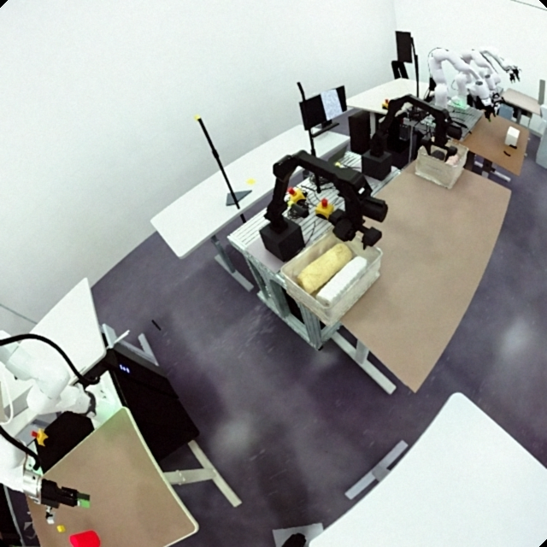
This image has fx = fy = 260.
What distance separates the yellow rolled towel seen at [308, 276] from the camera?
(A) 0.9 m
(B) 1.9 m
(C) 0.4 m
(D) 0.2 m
A
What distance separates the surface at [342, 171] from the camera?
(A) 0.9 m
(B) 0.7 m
B
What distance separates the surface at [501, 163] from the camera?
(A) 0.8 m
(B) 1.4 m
B
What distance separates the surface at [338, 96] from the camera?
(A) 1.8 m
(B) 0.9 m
A
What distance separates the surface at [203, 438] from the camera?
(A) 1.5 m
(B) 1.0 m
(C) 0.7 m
A
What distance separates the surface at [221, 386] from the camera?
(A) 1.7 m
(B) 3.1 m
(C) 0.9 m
A
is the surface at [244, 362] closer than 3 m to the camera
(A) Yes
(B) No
A
